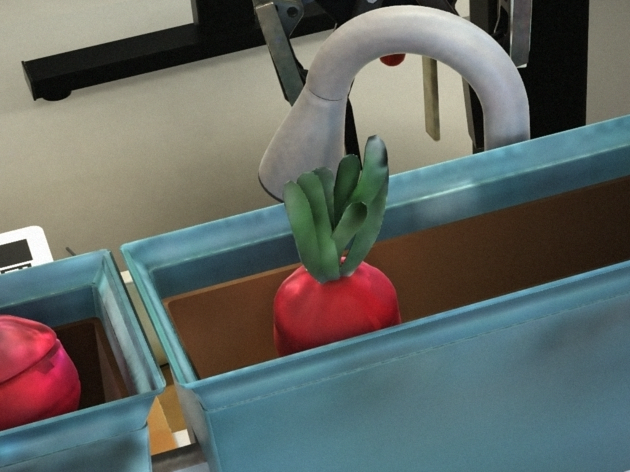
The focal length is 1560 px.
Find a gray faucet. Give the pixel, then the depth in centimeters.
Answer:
(387, 34), 65.0 centimeters

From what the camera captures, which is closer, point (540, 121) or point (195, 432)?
point (195, 432)

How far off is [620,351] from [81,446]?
0.699 ft

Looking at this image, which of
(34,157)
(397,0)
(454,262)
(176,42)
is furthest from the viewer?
(176,42)

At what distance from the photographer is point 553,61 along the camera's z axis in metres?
1.210

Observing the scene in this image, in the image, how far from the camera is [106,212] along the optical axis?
197.0 cm

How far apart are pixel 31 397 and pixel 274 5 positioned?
273 millimetres

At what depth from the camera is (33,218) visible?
6.469 feet

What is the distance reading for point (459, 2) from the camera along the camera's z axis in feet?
7.766

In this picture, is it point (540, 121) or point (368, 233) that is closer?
point (368, 233)

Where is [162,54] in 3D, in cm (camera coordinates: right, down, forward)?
(-21.6, -25.8, 221.9)

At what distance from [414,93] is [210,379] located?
164.0 cm

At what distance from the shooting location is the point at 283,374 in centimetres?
55.6

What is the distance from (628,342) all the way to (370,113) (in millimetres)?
1526

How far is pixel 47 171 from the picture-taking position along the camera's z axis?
2.060m

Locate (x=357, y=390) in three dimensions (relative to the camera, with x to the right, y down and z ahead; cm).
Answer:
(1.6, 5.7, 57.5)

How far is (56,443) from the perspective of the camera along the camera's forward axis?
54.3cm

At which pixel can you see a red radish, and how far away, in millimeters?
(337, 214), 566 millimeters

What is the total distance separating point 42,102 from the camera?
2.211 metres
